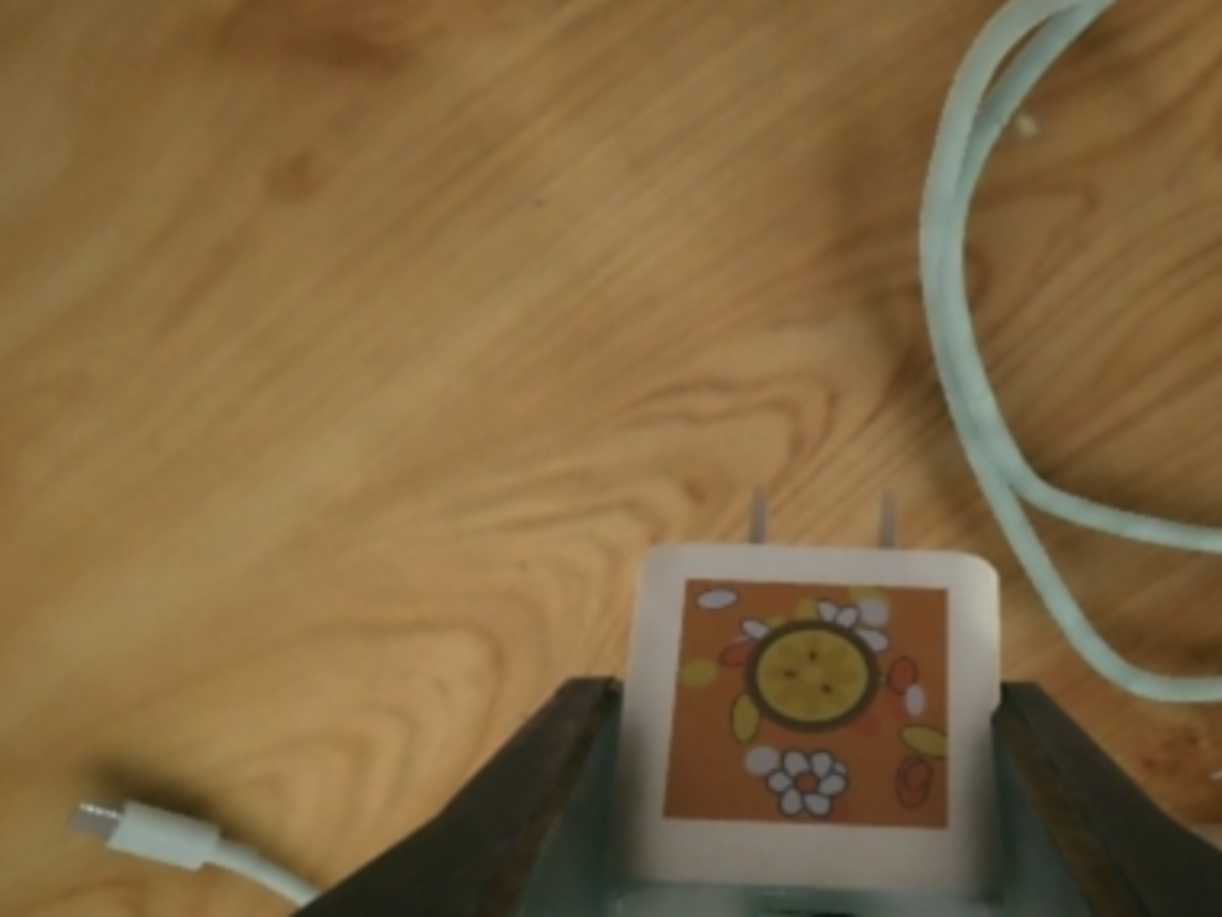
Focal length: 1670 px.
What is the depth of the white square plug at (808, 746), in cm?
13.8
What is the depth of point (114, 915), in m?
0.30
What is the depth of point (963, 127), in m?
0.20
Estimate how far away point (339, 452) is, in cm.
25.6
